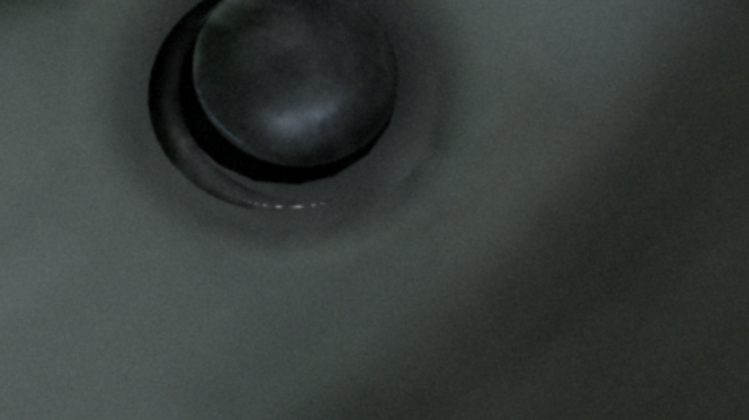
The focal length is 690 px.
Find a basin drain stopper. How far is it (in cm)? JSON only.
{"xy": [278, 80], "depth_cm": 11.6}
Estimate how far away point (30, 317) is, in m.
0.097
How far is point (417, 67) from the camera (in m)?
0.133
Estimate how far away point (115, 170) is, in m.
0.112
